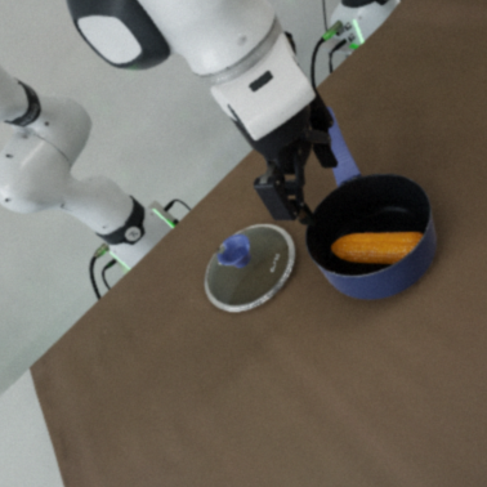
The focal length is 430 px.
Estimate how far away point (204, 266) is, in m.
0.797
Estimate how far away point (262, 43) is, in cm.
35.5
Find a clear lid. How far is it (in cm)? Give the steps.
Location: (268, 250)
Edge pixels: (213, 304), (285, 232)
Apparent size = sqrt((285 - 213)^2 + (304 - 232)^2) = 102 px
Real size: about 17.2 cm
Distance = focal length * real size / apparent size = 430 * 17.2 / 102 = 72.5 cm
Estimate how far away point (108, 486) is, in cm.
64.5
